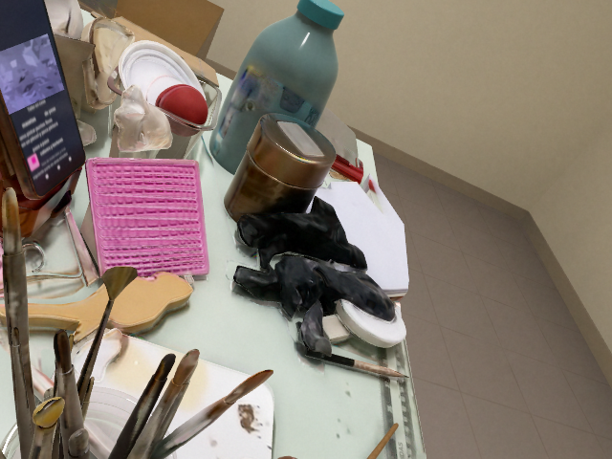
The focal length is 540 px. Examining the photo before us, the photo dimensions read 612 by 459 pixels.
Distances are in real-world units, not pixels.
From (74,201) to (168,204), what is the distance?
0.293 ft

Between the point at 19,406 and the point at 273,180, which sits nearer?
the point at 19,406

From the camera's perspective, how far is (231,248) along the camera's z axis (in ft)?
1.70

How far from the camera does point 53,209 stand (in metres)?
0.42

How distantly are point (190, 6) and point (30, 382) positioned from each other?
1.46 metres

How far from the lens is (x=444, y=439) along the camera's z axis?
1602 mm

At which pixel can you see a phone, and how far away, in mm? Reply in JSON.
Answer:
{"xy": [33, 140], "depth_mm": 372}

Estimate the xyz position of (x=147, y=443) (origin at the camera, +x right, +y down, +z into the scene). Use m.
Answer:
(-0.055, 0.074, 0.185)

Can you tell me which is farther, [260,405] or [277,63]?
[277,63]

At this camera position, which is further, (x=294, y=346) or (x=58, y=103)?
(x=294, y=346)

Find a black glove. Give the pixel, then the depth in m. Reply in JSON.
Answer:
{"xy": [303, 240], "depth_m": 0.547}

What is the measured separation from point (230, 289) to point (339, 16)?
0.972 ft

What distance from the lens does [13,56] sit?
1.140 ft

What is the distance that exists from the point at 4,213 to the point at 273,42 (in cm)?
44.6

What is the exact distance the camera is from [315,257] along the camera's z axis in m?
0.55

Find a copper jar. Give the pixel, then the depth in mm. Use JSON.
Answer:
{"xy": [277, 197], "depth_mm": 524}

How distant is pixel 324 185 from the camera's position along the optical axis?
705 mm

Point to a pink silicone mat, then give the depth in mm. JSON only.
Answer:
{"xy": [142, 227], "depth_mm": 430}

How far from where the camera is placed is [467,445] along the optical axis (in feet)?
5.34

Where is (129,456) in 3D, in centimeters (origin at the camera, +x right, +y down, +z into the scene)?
(-6.2, 8.0, 18.8)

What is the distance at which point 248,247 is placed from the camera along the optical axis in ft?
1.74
